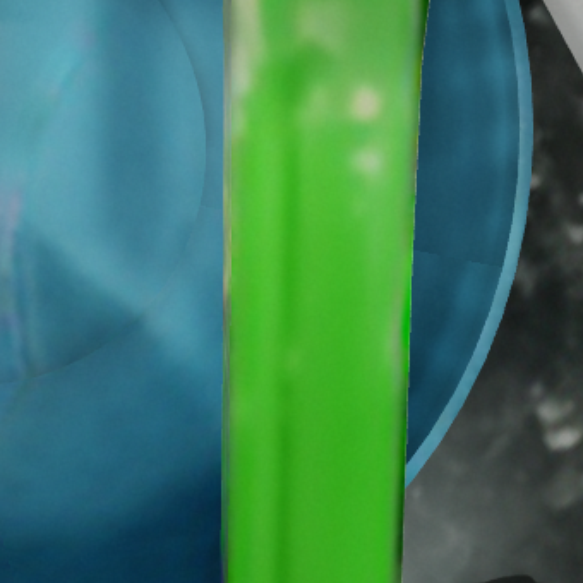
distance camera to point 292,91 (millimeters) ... 127
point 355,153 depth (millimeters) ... 130
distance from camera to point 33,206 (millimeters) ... 182
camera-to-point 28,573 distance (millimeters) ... 142
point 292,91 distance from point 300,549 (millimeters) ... 47
